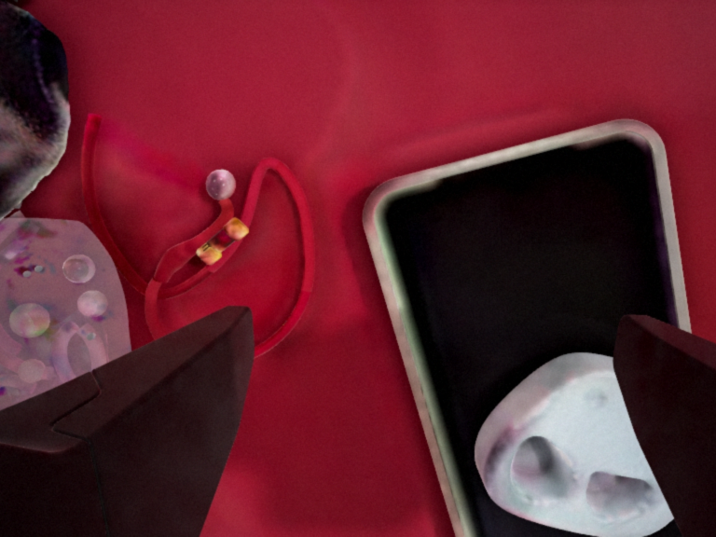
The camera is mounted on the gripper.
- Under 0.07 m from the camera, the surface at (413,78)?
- No
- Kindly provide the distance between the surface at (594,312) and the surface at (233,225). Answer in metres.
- It's about 0.100 m.
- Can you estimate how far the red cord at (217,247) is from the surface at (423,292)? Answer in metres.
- Roughly 0.056 m.
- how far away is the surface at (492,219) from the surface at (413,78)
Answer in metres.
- I'd say 0.042 m.
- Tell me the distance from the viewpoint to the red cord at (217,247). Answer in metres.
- Roughly 0.168 m from the viewpoint.
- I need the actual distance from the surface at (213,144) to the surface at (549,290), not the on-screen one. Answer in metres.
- It comes to 0.099 m.
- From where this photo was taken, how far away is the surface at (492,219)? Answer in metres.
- The camera is 0.162 m from the surface at (492,219).
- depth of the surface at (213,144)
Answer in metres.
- I'd say 0.172 m.
